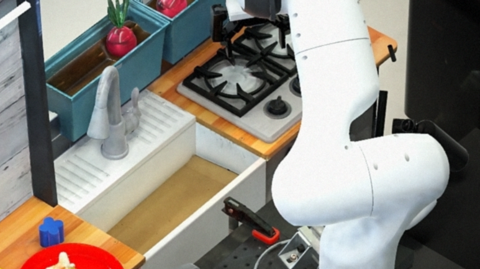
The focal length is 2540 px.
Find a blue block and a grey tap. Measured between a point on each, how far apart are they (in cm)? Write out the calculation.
Blue block: at (56, 228), depth ≈ 426.2 cm
Grey tap: at (100, 124), depth ≈ 427.6 cm
Difference across the image ≈ 19.0 cm
Depth difference = 427.6 - 426.2 = 1.4 cm
Straight-line distance = sqrt(difference across the image^2 + depth difference^2) = sqrt(19.0^2 + 1.4^2) = 19.1 cm
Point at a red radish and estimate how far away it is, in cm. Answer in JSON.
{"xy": [115, 41], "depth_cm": 443.0}
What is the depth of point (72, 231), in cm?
431.2
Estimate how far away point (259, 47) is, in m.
4.608
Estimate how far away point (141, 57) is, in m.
4.439
